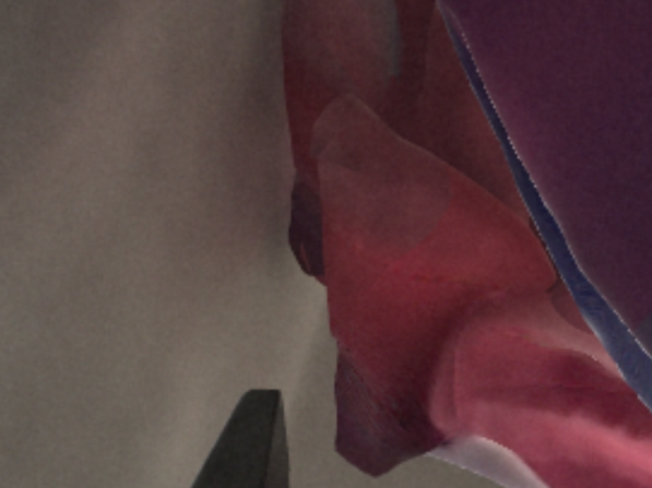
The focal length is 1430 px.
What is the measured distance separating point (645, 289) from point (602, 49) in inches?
0.93

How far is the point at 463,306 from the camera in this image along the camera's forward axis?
0.760 ft

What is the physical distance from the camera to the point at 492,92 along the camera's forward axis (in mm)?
133

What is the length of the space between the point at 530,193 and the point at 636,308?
3.6cm

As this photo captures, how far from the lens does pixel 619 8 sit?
12.1 centimetres

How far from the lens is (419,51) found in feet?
0.834

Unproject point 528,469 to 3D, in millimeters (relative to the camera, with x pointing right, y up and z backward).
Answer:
(36, -40, -251)

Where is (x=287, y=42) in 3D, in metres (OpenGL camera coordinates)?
(-0.006, 0.033, -0.234)

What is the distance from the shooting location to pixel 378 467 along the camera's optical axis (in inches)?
9.75

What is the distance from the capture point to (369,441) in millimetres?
243

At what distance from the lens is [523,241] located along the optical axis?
0.224 m

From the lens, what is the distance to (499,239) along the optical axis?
0.220 metres

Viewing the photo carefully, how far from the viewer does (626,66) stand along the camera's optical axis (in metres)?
0.117

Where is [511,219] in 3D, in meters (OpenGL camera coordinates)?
(0.029, 0.004, -0.223)
